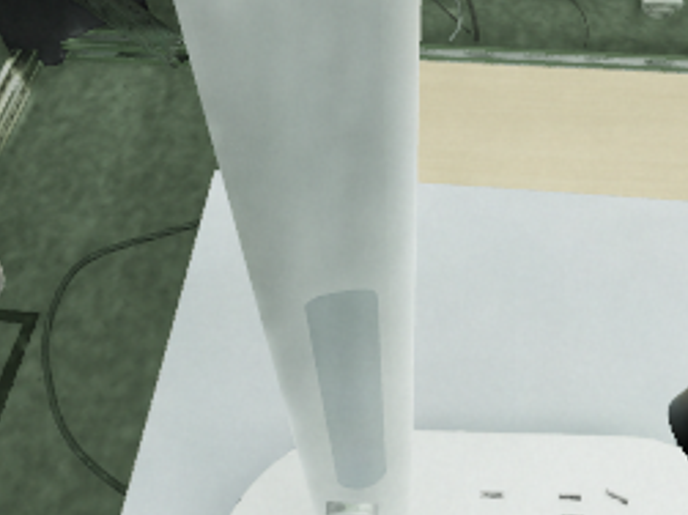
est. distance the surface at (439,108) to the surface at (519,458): 20.5cm.
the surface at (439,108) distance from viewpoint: 42.5cm.
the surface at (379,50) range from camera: 6.7cm.
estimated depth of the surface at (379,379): 11.7cm.
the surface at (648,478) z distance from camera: 27.0cm.
